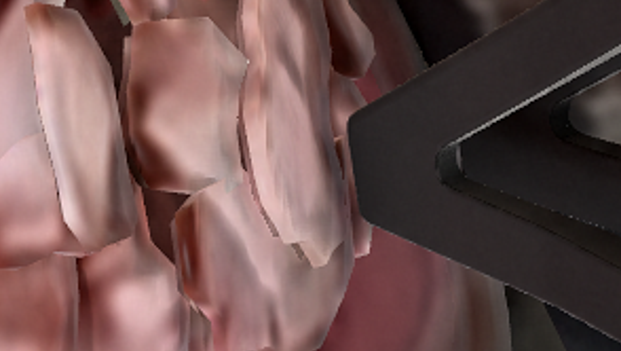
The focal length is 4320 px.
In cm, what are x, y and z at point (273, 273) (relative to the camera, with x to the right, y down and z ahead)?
(-0.5, 1.3, 55.6)

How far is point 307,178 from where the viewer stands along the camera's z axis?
1.827ft

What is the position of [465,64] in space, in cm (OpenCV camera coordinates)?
(2.0, -1.4, 55.2)

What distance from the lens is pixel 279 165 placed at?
1.782 ft

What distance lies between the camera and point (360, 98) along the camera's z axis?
595 millimetres

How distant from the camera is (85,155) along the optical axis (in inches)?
20.69

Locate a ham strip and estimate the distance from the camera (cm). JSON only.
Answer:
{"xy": [98, 142], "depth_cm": 52.8}

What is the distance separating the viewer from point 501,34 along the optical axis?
54.7 cm

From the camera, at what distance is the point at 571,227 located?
1.809 ft

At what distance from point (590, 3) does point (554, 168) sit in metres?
0.057

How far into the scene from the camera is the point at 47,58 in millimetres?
521

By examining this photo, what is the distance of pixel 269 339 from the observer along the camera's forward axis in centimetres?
55.4
